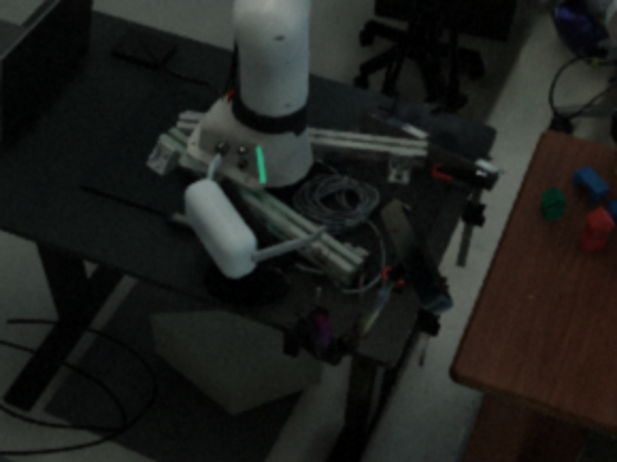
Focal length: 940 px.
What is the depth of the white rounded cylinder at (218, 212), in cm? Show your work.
True size: about 18.3 cm
Edge pixels: (185, 190), (279, 253)
Size in the image = sqrt((279 - 185)^2 + (253 - 190)^2) = 113 px
Depth = focal length * true size / size in the image = 940 * 18.3 / 113 = 152.2 cm
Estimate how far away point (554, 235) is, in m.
1.591
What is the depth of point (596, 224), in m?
1.513
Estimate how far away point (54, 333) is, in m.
2.345
